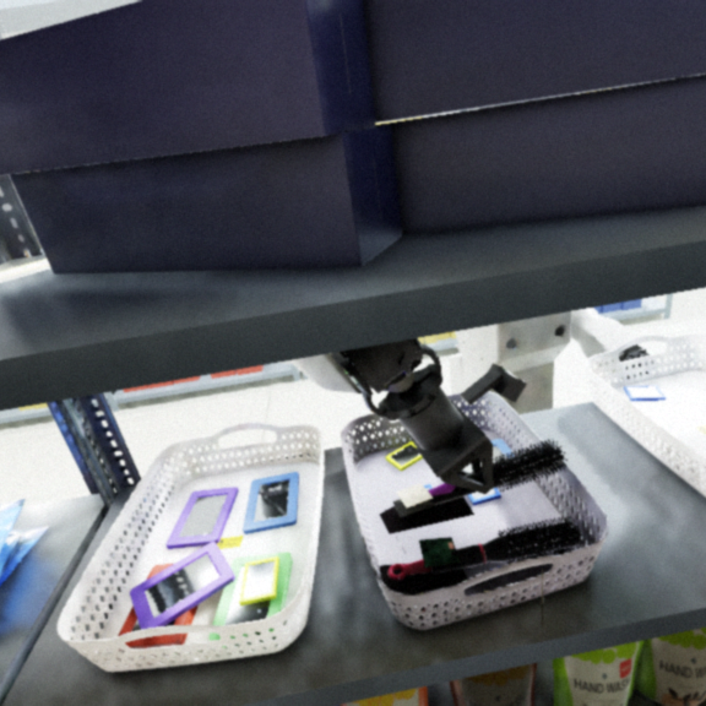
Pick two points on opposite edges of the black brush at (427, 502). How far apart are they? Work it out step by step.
True span ≈ 11.5 cm
Edges: (379, 514), (475, 492)
Apparent span = √((475 - 379)² + (514 - 492)²) = 98 px
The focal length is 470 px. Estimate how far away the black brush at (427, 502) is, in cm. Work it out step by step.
Depth = focal length · true span / apparent span = 470 · 11.5 / 98 = 55.2 cm
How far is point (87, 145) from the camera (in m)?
0.357
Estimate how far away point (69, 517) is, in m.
0.728
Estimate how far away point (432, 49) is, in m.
0.342
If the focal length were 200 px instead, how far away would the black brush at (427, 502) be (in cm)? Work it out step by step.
Depth = focal length · true span / apparent span = 200 · 11.5 / 98 = 23.5 cm
